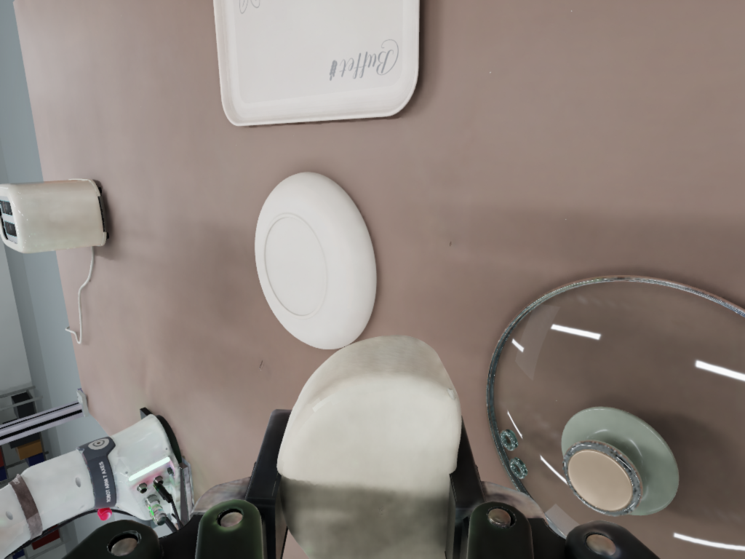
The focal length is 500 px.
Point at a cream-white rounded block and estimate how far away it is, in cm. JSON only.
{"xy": [373, 394], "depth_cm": 10.8}
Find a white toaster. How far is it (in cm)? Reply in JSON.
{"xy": [42, 205], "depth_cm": 93.2}
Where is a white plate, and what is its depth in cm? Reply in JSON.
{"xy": [293, 261], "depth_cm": 53.3}
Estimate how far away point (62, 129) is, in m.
1.131
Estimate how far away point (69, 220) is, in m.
0.964
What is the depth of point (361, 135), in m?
0.466
